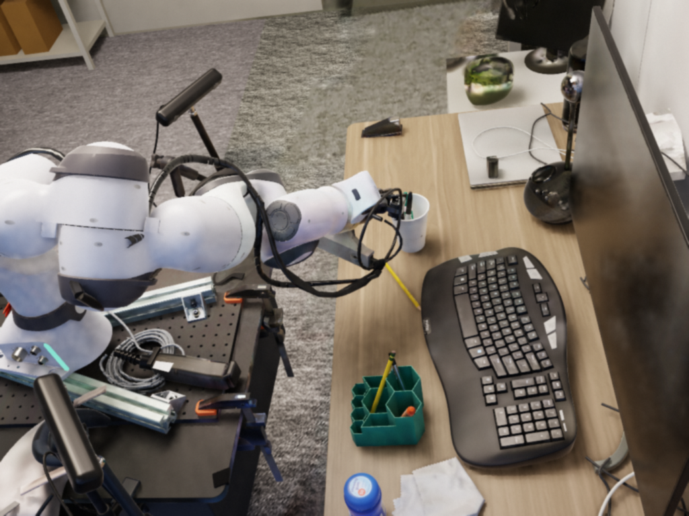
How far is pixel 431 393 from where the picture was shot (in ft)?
4.149

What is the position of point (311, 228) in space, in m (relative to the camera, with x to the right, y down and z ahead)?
(-0.054, -0.049, 1.143)

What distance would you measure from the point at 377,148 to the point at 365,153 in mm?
35

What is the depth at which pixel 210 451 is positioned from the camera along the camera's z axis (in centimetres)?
119.4

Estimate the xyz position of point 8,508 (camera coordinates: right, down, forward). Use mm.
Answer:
(-516, 385, 1069)

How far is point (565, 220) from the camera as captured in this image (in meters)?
1.481

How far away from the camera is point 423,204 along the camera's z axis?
1499 millimetres

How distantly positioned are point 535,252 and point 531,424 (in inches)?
17.89

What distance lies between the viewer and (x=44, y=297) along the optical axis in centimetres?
119.1

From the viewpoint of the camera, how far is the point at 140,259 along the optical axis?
0.895 metres

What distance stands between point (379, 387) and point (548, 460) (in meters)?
0.300

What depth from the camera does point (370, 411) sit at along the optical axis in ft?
4.088

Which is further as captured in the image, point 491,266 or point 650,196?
point 491,266

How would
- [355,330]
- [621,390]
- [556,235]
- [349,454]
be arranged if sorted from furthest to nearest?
[556,235] → [355,330] → [349,454] → [621,390]

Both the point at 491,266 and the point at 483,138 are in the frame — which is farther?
the point at 483,138

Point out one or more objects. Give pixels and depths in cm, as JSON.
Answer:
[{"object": "black keyboard", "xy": [517, 409], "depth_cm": 116.3}, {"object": "silver laptop", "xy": [520, 175], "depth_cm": 163.4}]

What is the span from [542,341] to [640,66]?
1.087 m

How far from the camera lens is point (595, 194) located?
1.179 m
